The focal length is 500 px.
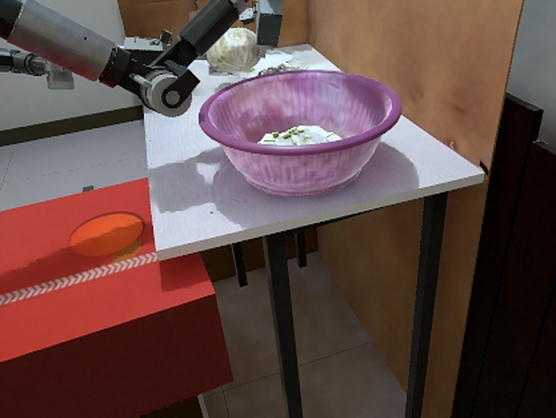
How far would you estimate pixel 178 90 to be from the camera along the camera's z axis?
744mm

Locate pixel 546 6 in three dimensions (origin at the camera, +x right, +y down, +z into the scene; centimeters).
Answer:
(43.0, -32.6, 75.3)

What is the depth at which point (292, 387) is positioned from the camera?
0.978 meters

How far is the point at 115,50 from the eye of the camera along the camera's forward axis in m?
0.767

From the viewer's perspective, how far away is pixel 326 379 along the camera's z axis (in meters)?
1.469

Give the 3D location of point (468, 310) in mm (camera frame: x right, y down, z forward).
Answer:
(384, 204, 972)

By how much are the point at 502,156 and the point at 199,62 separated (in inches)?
35.23

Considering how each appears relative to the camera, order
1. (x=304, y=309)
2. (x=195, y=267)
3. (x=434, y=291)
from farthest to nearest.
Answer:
(x=304, y=309) → (x=434, y=291) → (x=195, y=267)

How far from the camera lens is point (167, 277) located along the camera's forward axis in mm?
739

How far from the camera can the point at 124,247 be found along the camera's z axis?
0.807 metres

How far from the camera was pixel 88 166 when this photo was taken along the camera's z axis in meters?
2.707

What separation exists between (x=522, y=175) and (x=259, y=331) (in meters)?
1.111

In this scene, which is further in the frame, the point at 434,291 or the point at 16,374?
the point at 434,291

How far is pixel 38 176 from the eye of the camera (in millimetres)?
2655

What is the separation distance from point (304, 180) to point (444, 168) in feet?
0.836

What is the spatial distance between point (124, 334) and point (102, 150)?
92.48 inches

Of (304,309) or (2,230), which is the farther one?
(304,309)
